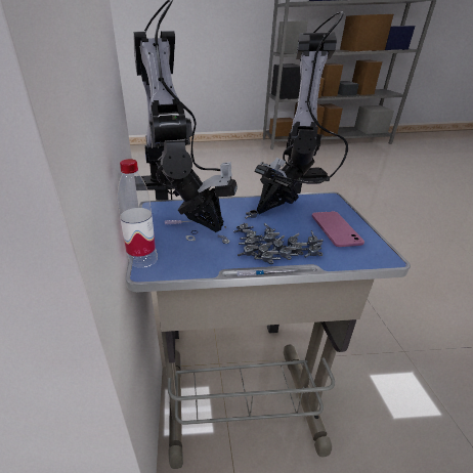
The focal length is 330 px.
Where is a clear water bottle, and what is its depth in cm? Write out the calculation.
Location: (141, 248)
Endpoints: (120, 221), (152, 217)
Size in pixels = sqrt((152 - 120)^2 + (221 - 217)^2) = 32 px
Actual size: about 6.2 cm
Distance = focal length * actual size / size in pixels = 330 * 6.2 / 32 = 63.9 cm
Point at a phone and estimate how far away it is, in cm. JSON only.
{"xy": [329, 222], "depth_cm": 82.6}
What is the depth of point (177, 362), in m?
1.31
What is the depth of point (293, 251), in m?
0.73
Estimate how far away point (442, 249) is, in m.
2.04
